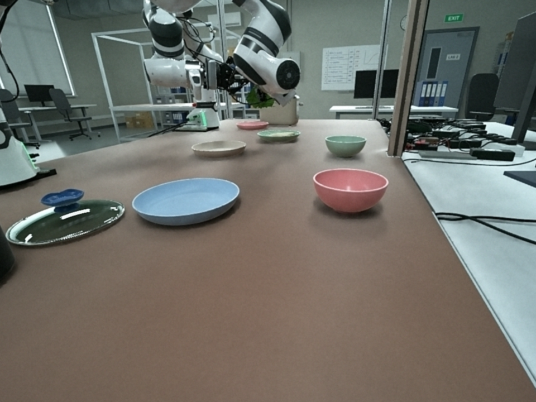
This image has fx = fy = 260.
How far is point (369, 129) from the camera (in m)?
1.496
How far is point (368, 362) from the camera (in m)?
0.222
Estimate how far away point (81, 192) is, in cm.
48.0
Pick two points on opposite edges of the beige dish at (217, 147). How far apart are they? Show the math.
Physical size ≈ 17.9 cm
Opposite edges: (192, 149), (244, 149)
Apparent size = 244 − 192 = 52 px
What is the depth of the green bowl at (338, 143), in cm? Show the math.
Physical size ≈ 11.8 cm
Opposite edges: (326, 146), (363, 146)
Apparent size = 363 − 326 = 37 px
Distance = focal length × physical size ÷ apparent size = 260 × 11.8 ÷ 37 = 82.9 cm
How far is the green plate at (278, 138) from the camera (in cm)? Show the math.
Physical size ≈ 17.5 cm
Opposite edges: (259, 136), (298, 136)
Apparent size = 298 − 259 = 39 px
Distance = focal length × physical size ÷ apparent size = 260 × 17.5 ÷ 39 = 116.7 cm
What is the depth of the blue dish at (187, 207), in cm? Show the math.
Physical size ≈ 19.3 cm
Opposite edges: (134, 209), (238, 194)
Apparent size = √((238 − 134)² + (209 − 194)²) = 105 px
Distance = focal length × physical size ÷ apparent size = 260 × 19.3 ÷ 105 = 47.8 cm
